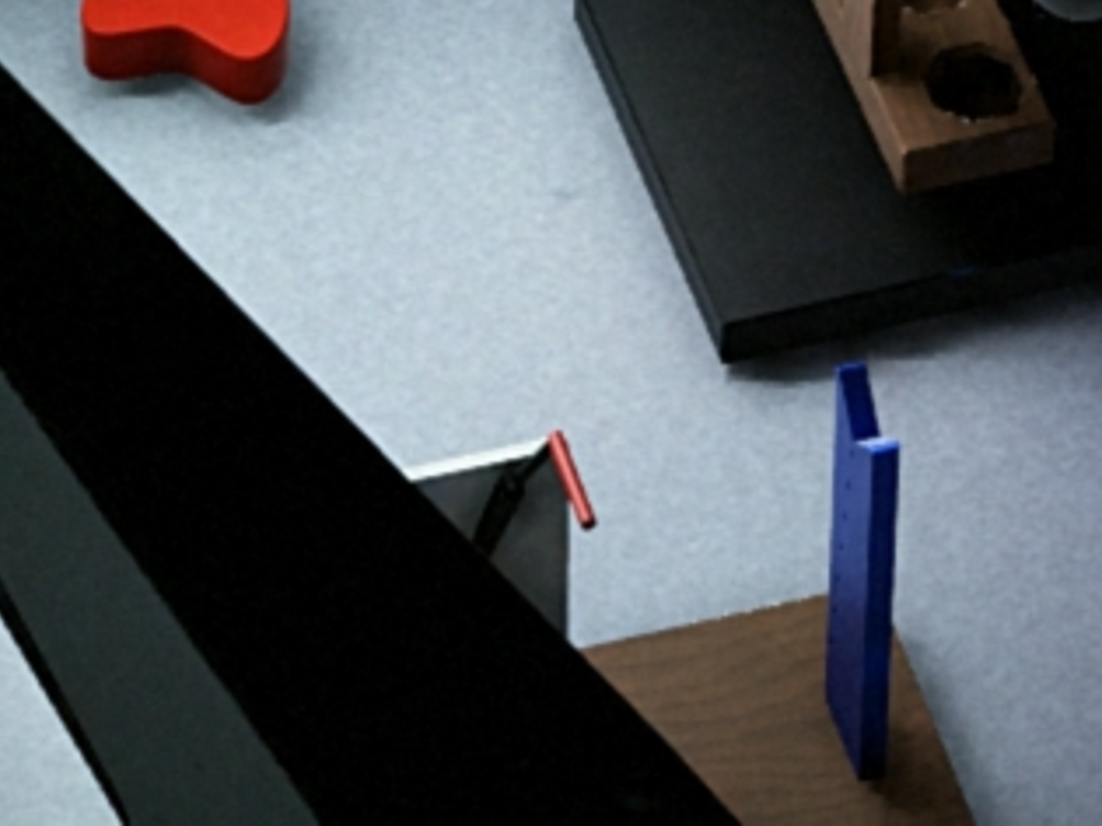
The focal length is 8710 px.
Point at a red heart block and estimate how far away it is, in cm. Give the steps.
Location: (162, 22)
Opposite edges: (81, 8), (290, 8)
Apparent size = 290 − 81 = 209 px
True size ≈ 5.5 cm
Depth = focal length × true size ÷ apparent size = 8710 × 5.5 ÷ 209 = 229.2 cm
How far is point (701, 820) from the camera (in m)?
1.575
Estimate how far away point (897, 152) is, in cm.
221.4
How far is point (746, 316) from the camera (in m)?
2.213
